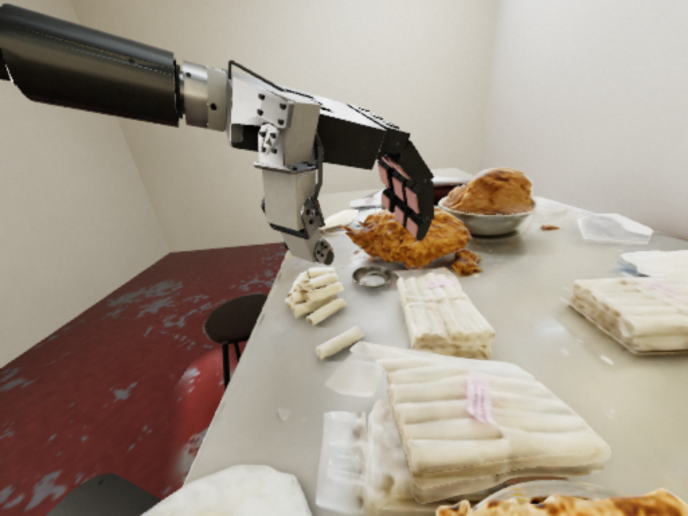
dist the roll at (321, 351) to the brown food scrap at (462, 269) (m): 0.35
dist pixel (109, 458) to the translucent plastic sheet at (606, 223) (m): 1.96
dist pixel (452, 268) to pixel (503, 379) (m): 0.35
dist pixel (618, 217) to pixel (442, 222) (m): 0.59
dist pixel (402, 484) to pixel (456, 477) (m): 0.04
